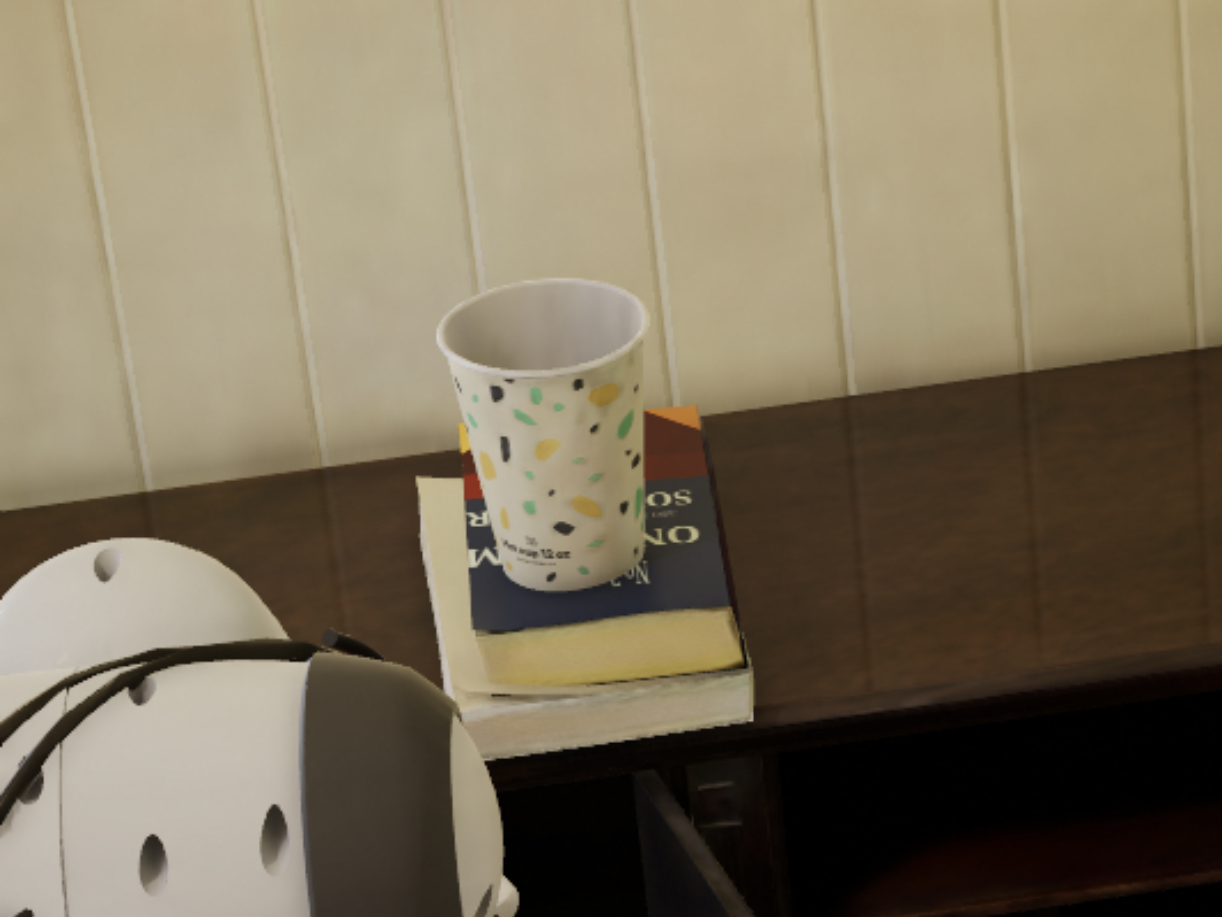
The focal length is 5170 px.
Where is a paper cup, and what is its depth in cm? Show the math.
Pixel: (577, 518)
Endpoints: (543, 278), (543, 590)
Apparent size = 590 - 278 = 312 px
True size: about 13.1 cm
Depth = focal length * true size / apparent size = 5170 * 13.1 / 312 = 217.1 cm
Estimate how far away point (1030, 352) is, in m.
2.447
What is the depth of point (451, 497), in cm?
229.7
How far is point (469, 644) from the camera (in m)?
2.176
